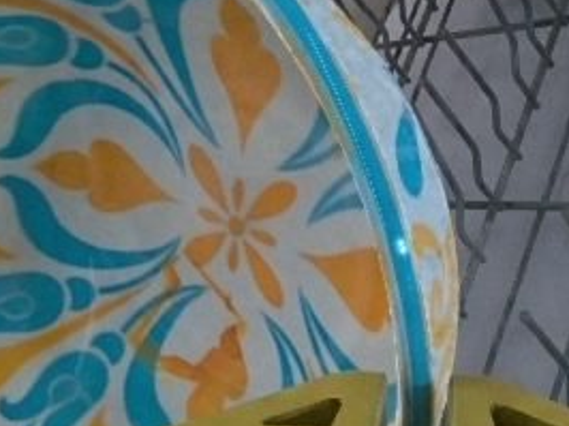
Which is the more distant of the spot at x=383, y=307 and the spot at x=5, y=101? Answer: the spot at x=5, y=101
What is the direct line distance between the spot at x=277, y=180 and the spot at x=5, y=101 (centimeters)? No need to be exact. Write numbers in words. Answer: five centimetres
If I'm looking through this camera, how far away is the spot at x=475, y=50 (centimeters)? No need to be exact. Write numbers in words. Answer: sixty-one centimetres
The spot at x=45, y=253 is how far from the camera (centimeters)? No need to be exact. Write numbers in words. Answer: eighteen centimetres
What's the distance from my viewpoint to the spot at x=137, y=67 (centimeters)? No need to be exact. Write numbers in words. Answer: sixteen centimetres
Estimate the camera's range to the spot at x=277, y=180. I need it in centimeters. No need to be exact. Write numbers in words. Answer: sixteen centimetres
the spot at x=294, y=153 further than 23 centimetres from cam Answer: no
